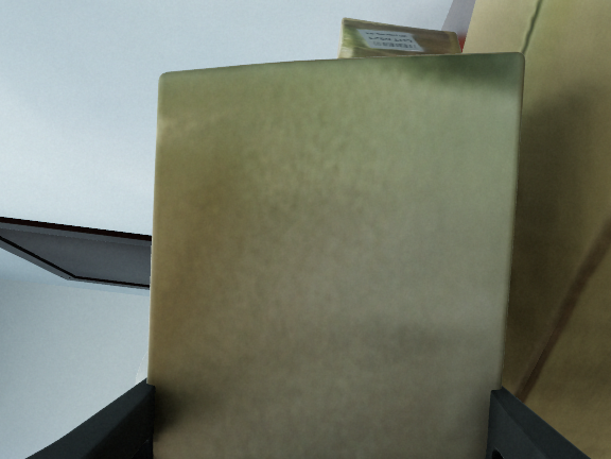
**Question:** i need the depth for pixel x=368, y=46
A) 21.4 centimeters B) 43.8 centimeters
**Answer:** B)

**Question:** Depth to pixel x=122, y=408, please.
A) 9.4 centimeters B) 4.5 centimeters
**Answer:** A)

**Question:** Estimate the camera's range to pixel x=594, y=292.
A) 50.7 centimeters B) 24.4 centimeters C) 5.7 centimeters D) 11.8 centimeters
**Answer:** D)

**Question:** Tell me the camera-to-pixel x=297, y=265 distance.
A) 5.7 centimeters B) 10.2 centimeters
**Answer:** B)

